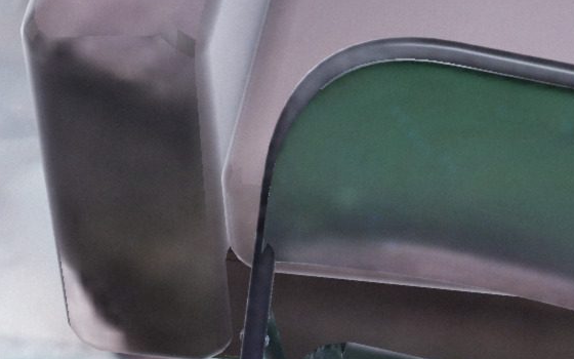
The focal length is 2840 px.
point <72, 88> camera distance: 2.73 metres
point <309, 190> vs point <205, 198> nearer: Point <309, 190>
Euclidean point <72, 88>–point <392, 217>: 0.44 metres
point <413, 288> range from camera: 2.90 metres
